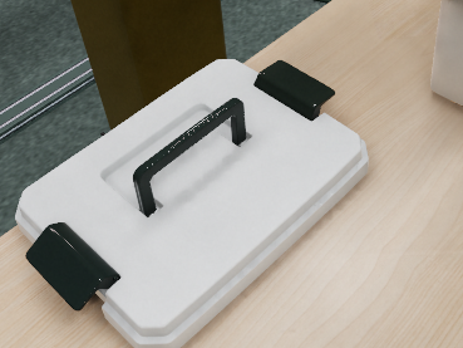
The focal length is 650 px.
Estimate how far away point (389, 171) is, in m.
0.533
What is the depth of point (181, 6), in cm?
87.3
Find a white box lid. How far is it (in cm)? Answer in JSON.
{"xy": [212, 214], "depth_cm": 47.8}
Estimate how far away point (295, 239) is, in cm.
48.6
